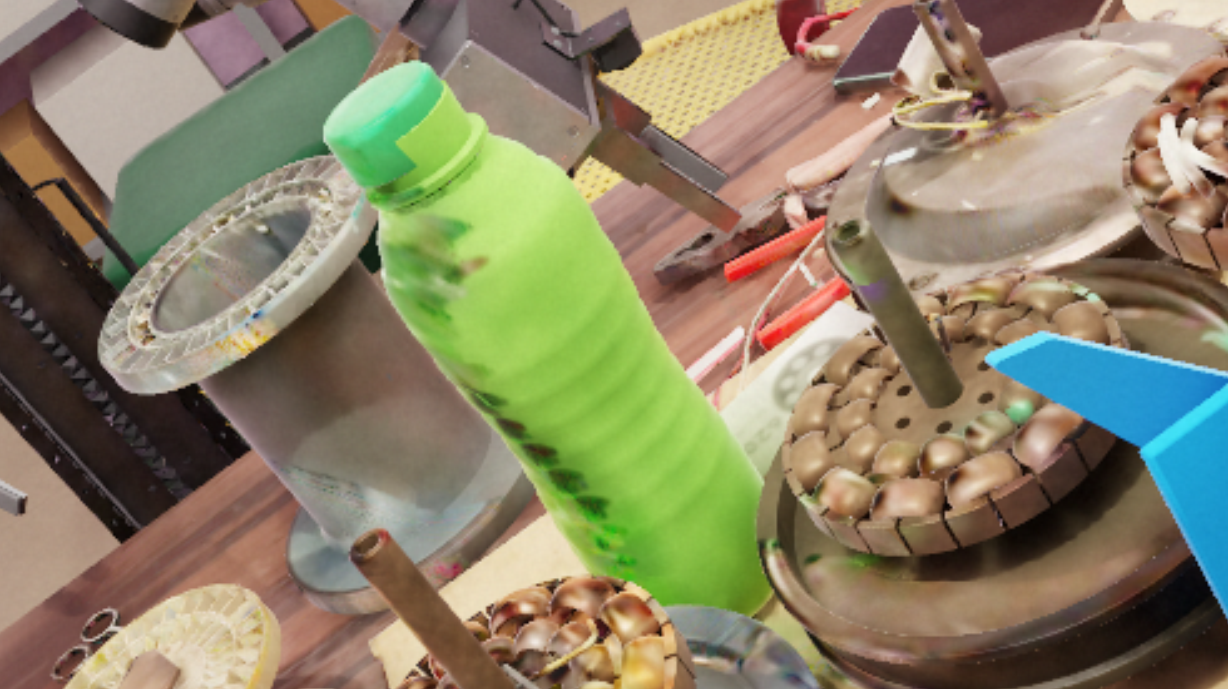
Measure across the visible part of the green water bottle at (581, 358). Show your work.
True size ≈ 7.5 cm
Edges: (489, 425), (649, 311)
Size in pixels = √((649 − 489)² + (425 − 311)²) = 196 px
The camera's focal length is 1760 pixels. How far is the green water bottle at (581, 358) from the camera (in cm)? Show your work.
Depth = focal length × true size ÷ size in pixels = 1760 × 7.5 ÷ 196 = 67.3 cm
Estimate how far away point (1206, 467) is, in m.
0.48
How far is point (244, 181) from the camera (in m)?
2.43
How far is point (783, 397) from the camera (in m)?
0.76
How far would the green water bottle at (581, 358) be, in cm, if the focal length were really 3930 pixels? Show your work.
Depth = focal length × true size ÷ size in pixels = 3930 × 7.5 ÷ 196 = 150.4 cm
